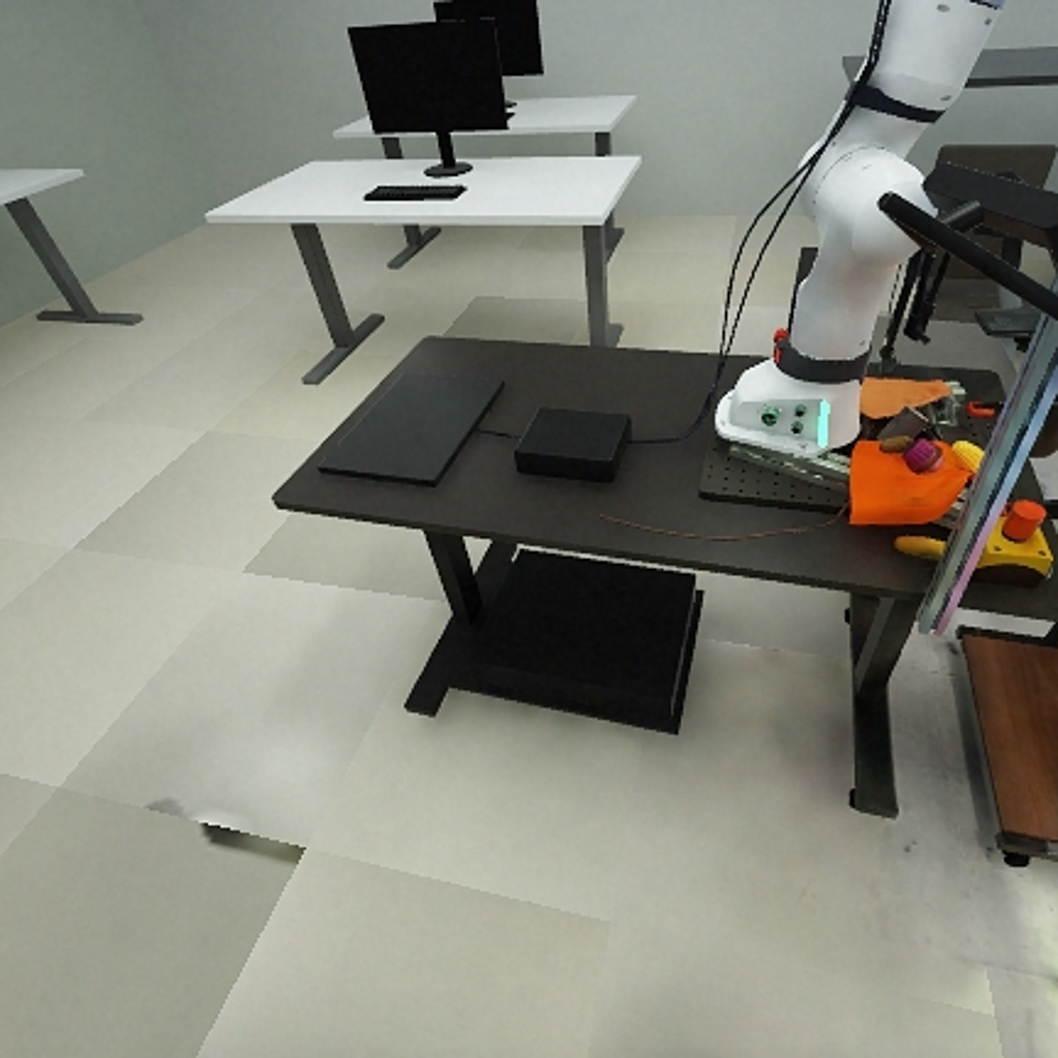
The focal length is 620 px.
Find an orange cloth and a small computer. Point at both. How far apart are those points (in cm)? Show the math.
Orange cloth: at (890, 486), depth ≈ 85.3 cm
Small computer: at (552, 451), depth ≈ 100.9 cm
Difference across the image ≈ 47.6 cm
Depth difference = 100.9 − 85.3 = 15.6 cm
Total distance = √(difference across the image² + depth difference²) = √(47.6² + 15.6²) = 50.1 cm
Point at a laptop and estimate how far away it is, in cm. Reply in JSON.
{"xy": [427, 437], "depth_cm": 112.4}
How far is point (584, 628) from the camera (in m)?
1.483
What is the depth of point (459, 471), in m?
1.072
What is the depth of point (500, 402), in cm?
122.4
